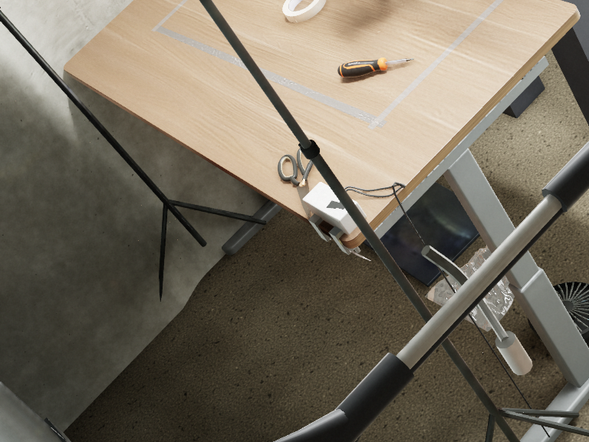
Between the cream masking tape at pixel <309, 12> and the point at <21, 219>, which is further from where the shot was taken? The point at <21, 219>.
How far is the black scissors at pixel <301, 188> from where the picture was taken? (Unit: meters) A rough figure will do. About 2.8 metres.
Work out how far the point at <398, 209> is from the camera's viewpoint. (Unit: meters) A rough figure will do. About 2.7 metres.
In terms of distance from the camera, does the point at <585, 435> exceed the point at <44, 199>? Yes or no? No.
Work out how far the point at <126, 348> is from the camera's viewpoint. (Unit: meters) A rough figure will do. About 4.2 metres.
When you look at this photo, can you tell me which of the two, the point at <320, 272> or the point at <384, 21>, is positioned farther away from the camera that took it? The point at <320, 272>.
